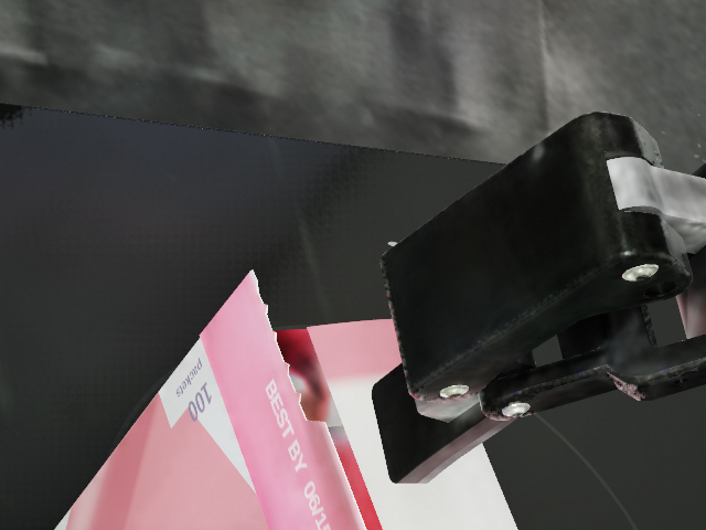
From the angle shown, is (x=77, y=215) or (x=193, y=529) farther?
(x=77, y=215)

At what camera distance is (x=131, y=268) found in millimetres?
780

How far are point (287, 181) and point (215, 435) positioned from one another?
0.275 m

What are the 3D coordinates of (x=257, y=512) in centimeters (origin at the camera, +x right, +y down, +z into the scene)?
(-2.2, 5.6, 55.4)

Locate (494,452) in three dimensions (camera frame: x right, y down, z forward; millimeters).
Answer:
(47, 61, 807)

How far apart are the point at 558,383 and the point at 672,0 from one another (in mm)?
595

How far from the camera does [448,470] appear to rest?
58.1 centimetres

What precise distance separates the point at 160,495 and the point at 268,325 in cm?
6.7

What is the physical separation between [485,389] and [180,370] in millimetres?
155

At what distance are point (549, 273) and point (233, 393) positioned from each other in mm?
172

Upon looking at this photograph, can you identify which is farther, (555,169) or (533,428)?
(533,428)

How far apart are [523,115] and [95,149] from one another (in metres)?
0.192

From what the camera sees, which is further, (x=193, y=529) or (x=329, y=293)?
(x=329, y=293)

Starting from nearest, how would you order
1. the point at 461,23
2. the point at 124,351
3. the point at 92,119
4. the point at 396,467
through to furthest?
the point at 396,467, the point at 124,351, the point at 92,119, the point at 461,23

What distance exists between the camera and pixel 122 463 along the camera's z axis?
60.6 cm

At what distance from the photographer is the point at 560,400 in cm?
44.4

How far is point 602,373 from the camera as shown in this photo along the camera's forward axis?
17.14 inches

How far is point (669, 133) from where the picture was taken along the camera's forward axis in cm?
95.7

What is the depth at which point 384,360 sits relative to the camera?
0.592 m

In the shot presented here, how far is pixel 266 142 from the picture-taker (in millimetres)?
841

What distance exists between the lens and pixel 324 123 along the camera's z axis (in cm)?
87.0

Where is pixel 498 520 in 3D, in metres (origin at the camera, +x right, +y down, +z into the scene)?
(0.034, 0.060, 0.580)

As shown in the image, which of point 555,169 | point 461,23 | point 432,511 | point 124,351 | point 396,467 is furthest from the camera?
point 461,23
